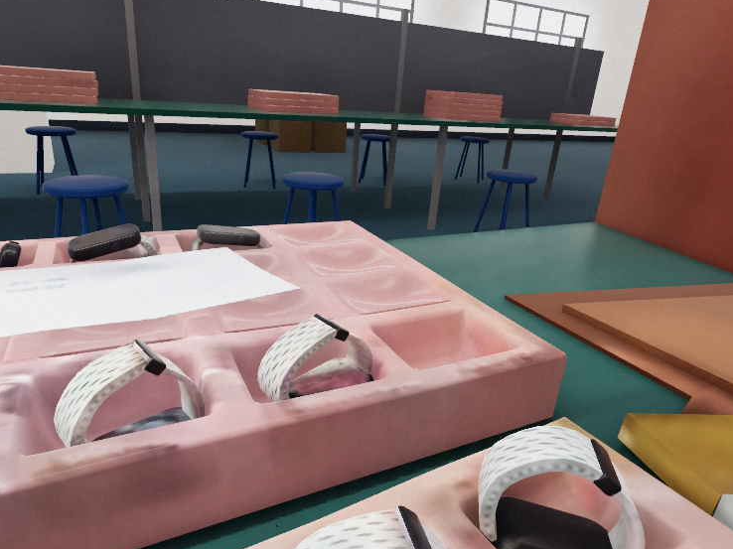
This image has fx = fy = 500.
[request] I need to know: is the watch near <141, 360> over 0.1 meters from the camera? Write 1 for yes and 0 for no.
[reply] 1
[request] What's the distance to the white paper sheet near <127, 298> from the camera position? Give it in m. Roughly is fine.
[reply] 0.31
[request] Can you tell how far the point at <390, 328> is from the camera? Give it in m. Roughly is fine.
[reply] 0.32
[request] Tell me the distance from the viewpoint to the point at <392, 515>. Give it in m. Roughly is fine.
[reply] 0.15
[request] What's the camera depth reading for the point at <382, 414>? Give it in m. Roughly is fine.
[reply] 0.24
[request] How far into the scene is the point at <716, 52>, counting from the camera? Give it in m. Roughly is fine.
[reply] 0.62
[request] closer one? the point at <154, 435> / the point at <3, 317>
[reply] point at <154, 435>
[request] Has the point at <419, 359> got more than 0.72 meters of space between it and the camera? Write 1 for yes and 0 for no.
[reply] 0
